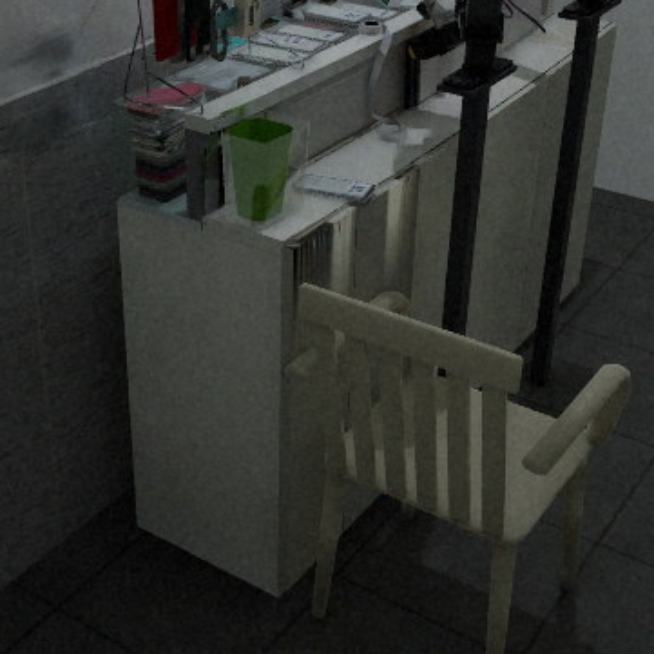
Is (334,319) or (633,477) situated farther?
(633,477)

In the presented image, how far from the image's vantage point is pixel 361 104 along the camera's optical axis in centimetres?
268.3

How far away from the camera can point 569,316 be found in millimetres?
3771

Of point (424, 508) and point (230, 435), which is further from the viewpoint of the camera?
point (230, 435)

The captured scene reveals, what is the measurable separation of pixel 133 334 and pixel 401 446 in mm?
683

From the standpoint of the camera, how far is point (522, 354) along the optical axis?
140.59 inches

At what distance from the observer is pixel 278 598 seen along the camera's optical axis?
2667mm

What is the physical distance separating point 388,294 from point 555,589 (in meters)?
0.788

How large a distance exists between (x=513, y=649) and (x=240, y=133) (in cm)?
124.5

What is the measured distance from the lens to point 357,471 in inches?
92.58

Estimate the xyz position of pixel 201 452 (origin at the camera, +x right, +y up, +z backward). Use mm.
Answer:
(-277, -276, -2596)

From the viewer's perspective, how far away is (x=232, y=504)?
2.615m

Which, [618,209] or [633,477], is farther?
[618,209]

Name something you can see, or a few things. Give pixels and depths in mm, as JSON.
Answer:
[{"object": "black rectangular slab", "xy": [200, 15], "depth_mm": 2218}, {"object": "chair", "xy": [415, 426], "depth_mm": 2164}, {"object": "plastic container", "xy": [279, 169], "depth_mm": 2202}]

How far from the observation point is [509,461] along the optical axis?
7.942 feet

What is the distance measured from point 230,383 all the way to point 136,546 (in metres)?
0.588

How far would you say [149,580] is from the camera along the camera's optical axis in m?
2.698

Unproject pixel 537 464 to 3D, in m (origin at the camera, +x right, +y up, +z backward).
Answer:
(0.359, -0.235, -2.054)
